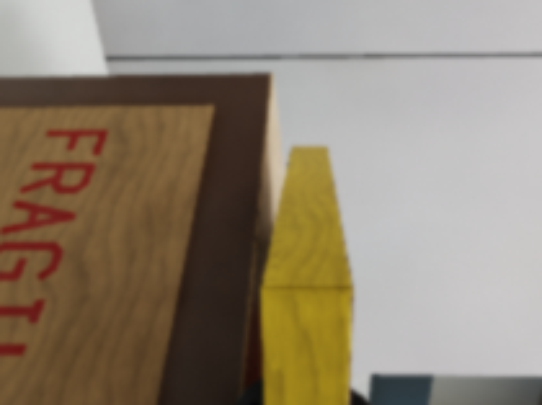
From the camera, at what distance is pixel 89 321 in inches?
6.32

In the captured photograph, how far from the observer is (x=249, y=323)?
0.154m

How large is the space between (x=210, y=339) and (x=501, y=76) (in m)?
0.360

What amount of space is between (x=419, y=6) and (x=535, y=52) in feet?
0.361

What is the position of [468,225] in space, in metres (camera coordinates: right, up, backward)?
(0.208, -0.023, -0.470)

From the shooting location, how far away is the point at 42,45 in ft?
1.080

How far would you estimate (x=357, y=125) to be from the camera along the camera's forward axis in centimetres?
42.8

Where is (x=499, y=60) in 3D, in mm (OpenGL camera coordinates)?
(200, 123, -384)

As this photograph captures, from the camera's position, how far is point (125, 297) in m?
0.164

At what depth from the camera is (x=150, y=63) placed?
421 millimetres

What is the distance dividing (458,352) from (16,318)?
0.529 m

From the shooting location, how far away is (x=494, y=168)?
43.5 centimetres

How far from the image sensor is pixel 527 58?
38.0 cm

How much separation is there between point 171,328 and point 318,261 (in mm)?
82

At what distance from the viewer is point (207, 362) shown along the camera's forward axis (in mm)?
148

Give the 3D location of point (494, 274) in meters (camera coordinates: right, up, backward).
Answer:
(0.250, -0.078, -0.498)
